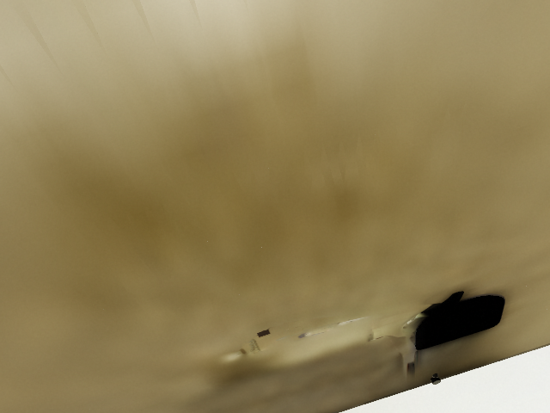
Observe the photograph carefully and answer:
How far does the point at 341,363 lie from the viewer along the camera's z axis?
6.803 ft

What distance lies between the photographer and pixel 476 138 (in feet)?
4.194

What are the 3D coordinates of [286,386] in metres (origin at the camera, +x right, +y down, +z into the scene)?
(0.063, 0.977, 2.116)

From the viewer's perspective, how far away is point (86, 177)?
42.68 inches

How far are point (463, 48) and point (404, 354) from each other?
65.84 inches

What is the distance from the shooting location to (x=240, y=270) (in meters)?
1.452

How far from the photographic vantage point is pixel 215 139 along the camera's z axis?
1.090 metres

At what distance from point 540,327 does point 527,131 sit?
5.086ft

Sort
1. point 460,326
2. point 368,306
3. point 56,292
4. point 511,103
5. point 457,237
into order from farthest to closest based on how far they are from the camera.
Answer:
point 460,326
point 368,306
point 457,237
point 56,292
point 511,103

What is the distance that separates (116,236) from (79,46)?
1.904ft

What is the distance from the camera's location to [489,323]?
2.110m

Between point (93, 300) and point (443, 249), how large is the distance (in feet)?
4.516

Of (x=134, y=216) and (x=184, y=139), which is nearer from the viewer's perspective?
(x=184, y=139)

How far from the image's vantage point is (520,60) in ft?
3.693

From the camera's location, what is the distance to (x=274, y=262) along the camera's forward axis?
1463 mm

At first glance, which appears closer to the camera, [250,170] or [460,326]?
[250,170]

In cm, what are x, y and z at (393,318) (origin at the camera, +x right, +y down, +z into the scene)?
(57.3, 54.4, 189.0)

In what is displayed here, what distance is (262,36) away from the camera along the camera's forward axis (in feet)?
3.086

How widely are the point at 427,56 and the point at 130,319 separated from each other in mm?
1362

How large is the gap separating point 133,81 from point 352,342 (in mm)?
1594

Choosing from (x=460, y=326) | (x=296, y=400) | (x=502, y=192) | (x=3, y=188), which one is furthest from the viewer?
(x=296, y=400)

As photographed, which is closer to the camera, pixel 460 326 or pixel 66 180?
pixel 66 180

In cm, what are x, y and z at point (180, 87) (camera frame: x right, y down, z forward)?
(-23.8, -29.9, 97.8)
